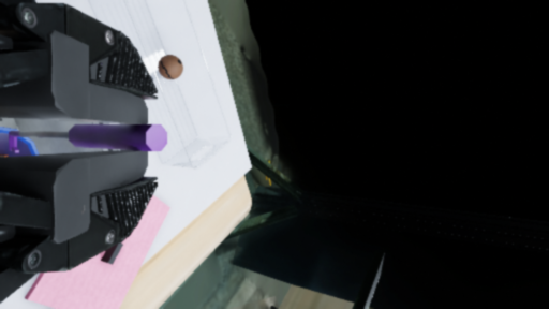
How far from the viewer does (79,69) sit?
122mm

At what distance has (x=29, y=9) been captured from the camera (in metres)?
0.102

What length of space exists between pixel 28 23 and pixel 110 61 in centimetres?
4.3

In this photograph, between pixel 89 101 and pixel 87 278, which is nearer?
pixel 89 101

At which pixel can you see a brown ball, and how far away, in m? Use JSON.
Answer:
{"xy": [176, 69], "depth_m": 0.518}

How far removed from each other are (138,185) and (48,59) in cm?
7.3

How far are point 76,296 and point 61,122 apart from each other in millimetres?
232

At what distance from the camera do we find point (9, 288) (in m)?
0.103

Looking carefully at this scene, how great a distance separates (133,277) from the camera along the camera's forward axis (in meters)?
0.503

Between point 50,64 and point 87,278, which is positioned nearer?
point 50,64

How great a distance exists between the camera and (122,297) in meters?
0.489

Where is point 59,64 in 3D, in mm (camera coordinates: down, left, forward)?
(-28, 68, 112)

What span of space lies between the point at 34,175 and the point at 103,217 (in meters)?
0.033

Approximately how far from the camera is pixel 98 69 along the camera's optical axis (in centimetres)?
13.5

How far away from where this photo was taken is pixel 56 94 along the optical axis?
111 millimetres

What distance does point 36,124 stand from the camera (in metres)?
0.357

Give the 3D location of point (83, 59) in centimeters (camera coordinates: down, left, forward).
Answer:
(-3.3, 6.7, 12.4)

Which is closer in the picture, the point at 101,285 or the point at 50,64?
the point at 50,64
